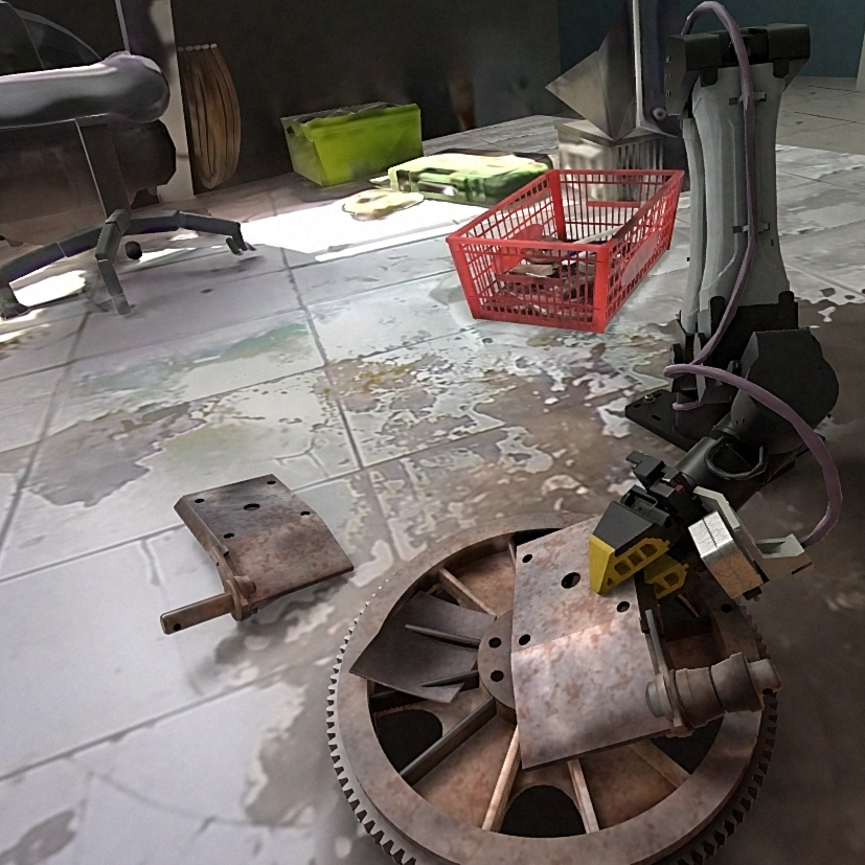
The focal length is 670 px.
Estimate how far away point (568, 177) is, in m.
1.720
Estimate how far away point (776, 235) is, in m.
0.519
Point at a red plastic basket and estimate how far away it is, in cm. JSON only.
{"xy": [505, 263], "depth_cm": 118.6}
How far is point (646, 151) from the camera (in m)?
1.492
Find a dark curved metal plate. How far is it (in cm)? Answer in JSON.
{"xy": [395, 666], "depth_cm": 50.2}
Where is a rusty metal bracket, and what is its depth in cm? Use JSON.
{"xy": [630, 697], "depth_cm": 43.0}
